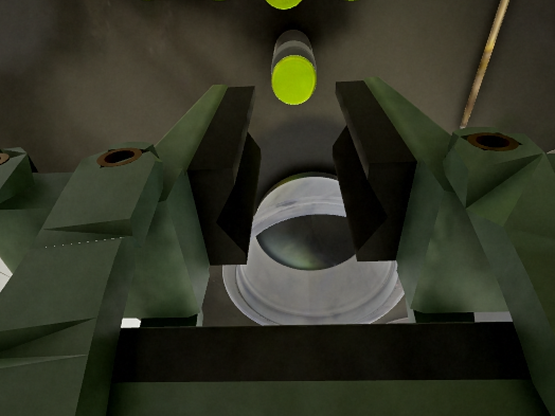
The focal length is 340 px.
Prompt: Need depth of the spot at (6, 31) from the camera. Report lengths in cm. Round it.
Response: 18cm

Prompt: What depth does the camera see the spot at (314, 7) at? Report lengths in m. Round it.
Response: 0.17m

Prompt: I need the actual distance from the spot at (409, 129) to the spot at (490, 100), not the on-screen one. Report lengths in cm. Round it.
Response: 16cm

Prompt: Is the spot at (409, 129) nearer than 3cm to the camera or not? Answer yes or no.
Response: No

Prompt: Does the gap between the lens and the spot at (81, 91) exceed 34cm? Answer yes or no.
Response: No

